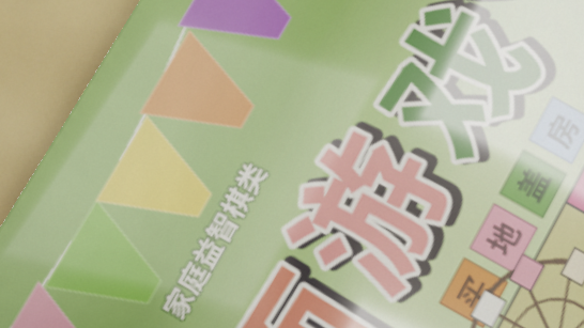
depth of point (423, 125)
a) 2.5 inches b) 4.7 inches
b) 4.7 inches
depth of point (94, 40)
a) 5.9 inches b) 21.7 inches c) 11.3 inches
a) 5.9 inches
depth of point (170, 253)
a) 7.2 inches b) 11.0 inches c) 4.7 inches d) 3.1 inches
c) 4.7 inches
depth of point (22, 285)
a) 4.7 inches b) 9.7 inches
a) 4.7 inches
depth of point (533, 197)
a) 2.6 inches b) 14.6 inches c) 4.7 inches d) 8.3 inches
c) 4.7 inches
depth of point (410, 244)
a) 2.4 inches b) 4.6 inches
b) 4.6 inches
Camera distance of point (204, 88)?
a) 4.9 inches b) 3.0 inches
a) 4.9 inches
